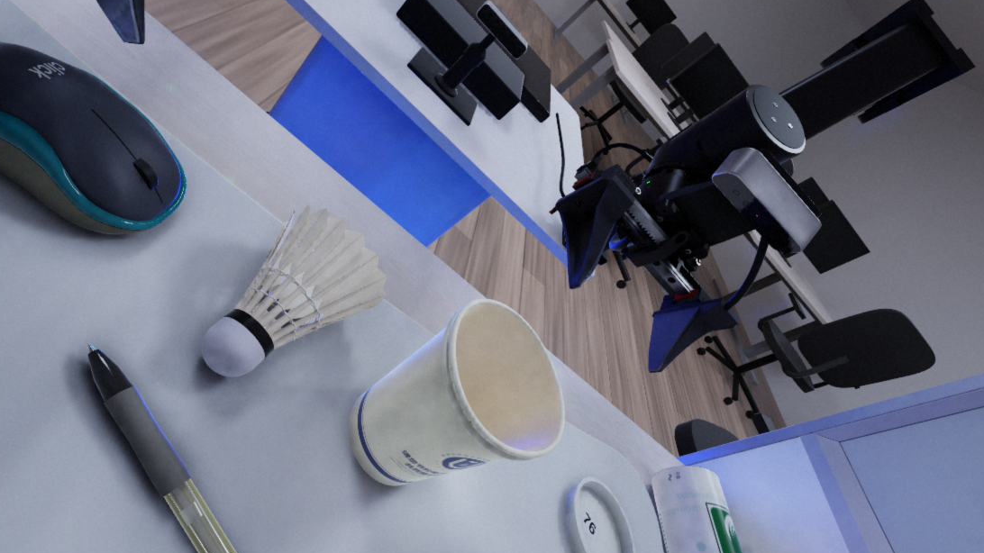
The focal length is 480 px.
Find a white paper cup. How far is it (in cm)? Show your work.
Location: (507, 404)
Edges: (352, 409), (554, 369)
Span in the image = sqrt((554 - 352)**2 + (409 - 369)**2) = 206 px
True span ~ 10.3 cm
Distance from the camera = focal length * true span / span in the image = 480 * 10.3 / 206 = 24.0 cm
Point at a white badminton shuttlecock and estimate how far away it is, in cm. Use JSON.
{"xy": [301, 258], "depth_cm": 22.1}
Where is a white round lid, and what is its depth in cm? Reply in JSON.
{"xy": [595, 518], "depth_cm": 33.6}
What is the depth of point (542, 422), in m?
0.220
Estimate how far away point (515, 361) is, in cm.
24.0
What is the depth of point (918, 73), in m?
0.447
